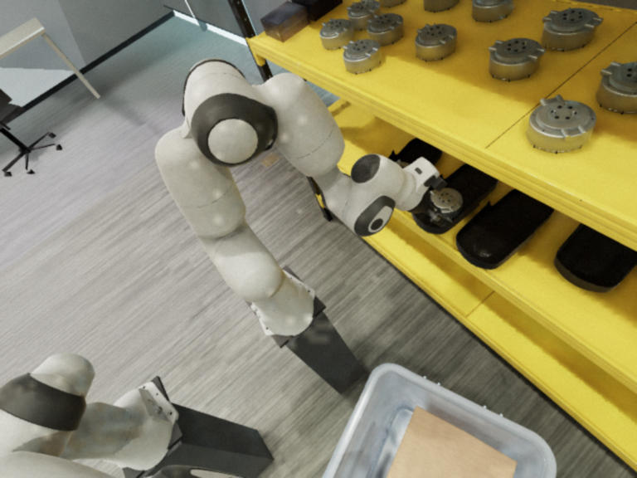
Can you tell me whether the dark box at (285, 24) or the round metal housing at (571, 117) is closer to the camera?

round metal housing

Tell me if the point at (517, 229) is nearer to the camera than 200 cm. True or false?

True

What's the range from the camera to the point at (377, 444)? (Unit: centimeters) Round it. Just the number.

112

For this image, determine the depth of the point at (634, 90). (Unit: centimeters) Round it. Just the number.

58

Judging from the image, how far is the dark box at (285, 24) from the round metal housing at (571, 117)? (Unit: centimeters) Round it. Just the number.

86

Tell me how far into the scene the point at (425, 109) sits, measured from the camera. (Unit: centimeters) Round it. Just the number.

75

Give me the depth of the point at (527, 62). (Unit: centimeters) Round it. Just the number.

69

